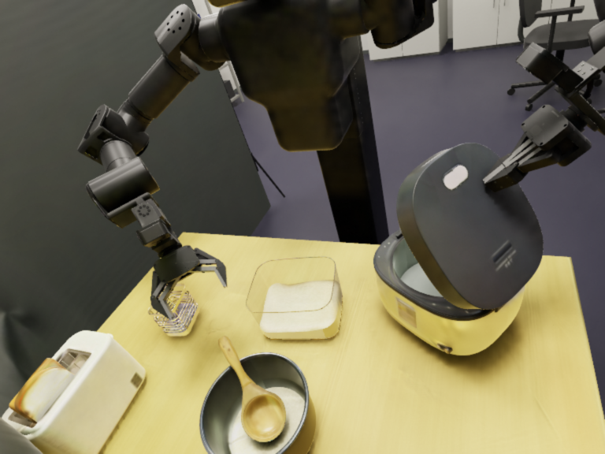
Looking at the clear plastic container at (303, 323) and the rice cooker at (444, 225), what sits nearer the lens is the rice cooker.
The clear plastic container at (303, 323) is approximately 9.0 inches in width.
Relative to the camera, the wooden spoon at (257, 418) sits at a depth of 27.2 inches.
